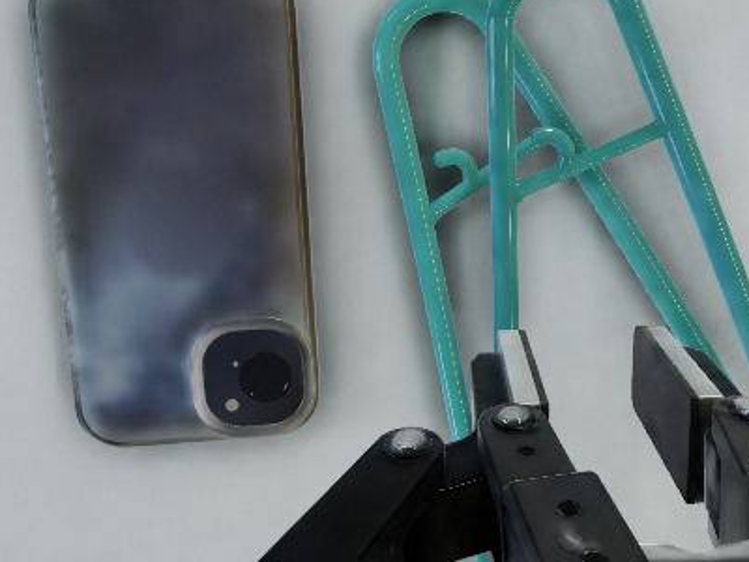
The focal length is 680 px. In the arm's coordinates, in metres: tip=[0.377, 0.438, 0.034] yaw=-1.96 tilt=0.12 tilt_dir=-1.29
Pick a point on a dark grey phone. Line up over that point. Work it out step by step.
Dark grey phone: at (203, 229)
Going straight down, the gripper lands at: (511, 282)
Gap right in the image ≈ -0.100 m
Gap up in the image ≈ 0.027 m
Image right, in the arm's axes = (cos(yaw), sin(yaw)) = (cos(-1.96), sin(-1.96)) = (-0.379, -0.925)
Image up, in the arm's axes = (-sin(yaw), cos(yaw)) = (0.925, -0.379)
Move = gap right × image right + gap up × image up = -0.100 × (-0.379, -0.925) + 0.027 × (0.925, -0.379) = (0.063, 0.082) m
New position = tip + move = (0.377, 0.438) + (0.063, 0.082) = (0.440, 0.520) m
Length of the move = √(0.063² + 0.082²) = 0.103 m
Lined up before the move (within 0.02 m)? 0.103 ≥ 0.02, so no
